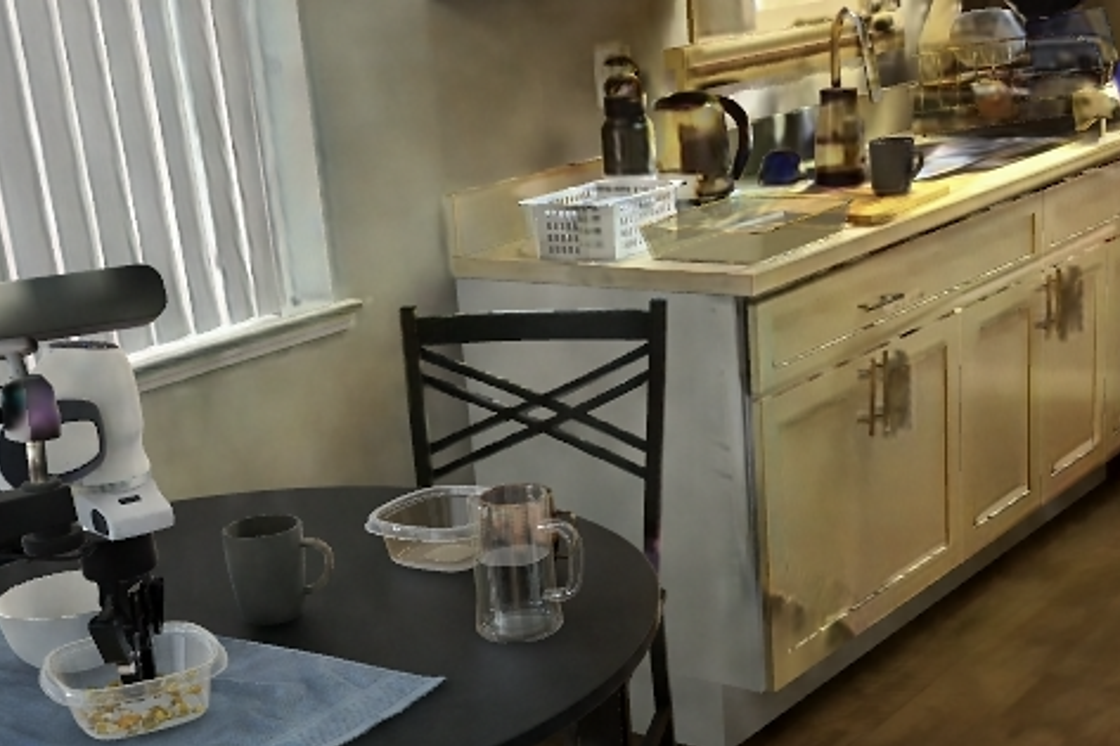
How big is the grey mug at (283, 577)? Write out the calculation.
Actual size ~ 12.8 cm
Endpoints: (270, 513), (292, 620)
Apparent size = sqrt((292 - 270)**2 + (620 - 513)**2) = 109 px
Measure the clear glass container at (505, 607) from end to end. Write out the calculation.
Actual size ~ 17.0 cm
Endpoints: (520, 483), (533, 639)
Apparent size = sqrt((533 - 520)**2 + (639 - 483)**2) = 157 px
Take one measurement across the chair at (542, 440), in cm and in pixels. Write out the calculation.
Actual size ~ 43.0 cm
Endpoints: (412, 440), (665, 440)
Apparent size = 665 - 412 = 253 px
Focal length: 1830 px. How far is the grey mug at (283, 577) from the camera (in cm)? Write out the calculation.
Depth = focal length * actual size / apparent size = 1830 * 12.8 / 109 = 214.9 cm
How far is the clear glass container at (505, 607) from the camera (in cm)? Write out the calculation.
Depth = focal length * actual size / apparent size = 1830 * 17.0 / 157 = 198.2 cm
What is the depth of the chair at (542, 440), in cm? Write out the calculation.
Depth = focal length * actual size / apparent size = 1830 * 43.0 / 253 = 311.0 cm
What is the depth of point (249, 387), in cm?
301.8
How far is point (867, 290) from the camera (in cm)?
333.4
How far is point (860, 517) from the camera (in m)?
3.438
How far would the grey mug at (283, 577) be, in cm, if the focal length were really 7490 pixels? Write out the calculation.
Depth = focal length * actual size / apparent size = 7490 * 12.8 / 109 = 879.6 cm
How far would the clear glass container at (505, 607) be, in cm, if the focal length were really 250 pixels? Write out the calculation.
Depth = focal length * actual size / apparent size = 250 * 17.0 / 157 = 27.1 cm
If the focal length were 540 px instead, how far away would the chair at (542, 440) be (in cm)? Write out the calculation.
Depth = focal length * actual size / apparent size = 540 * 43.0 / 253 = 91.8 cm
